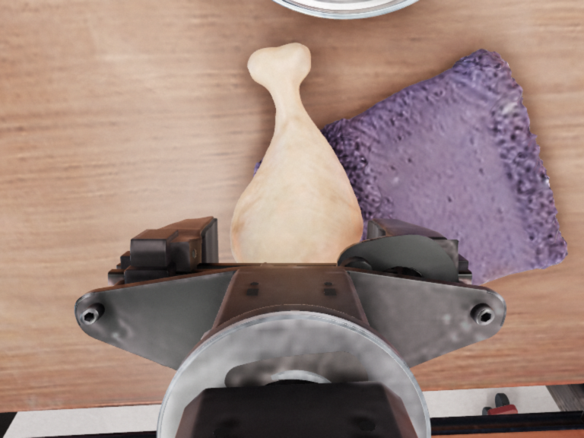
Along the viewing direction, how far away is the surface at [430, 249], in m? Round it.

0.12 m

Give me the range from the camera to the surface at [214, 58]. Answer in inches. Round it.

7 in

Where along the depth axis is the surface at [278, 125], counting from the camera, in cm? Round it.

17 cm

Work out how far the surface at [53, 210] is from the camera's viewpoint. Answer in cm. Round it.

21 cm

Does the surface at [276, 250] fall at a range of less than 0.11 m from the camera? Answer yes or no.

no

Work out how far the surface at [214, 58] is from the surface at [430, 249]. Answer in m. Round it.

0.11 m

